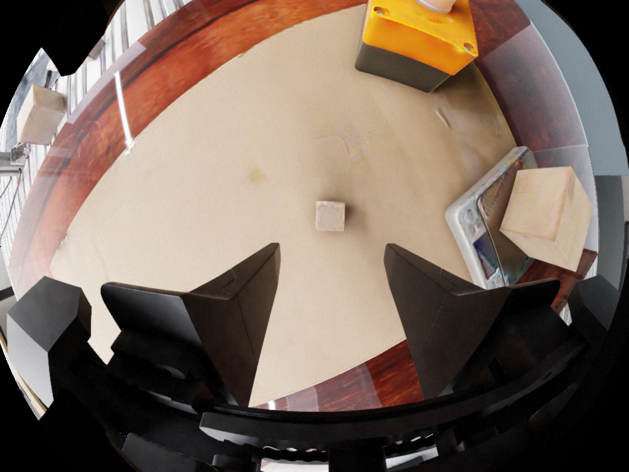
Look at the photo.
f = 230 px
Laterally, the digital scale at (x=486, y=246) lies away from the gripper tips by 5 inches to the right.
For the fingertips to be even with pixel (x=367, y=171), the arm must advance 3 inches.
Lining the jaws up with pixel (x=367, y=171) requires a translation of 1 inch to the right and 1 inch up.
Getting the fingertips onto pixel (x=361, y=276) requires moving 1 inch to the right, 2 inches down and 2 inches forward.
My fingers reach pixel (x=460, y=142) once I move 5 inches to the right, 2 inches up and 3 inches forward.
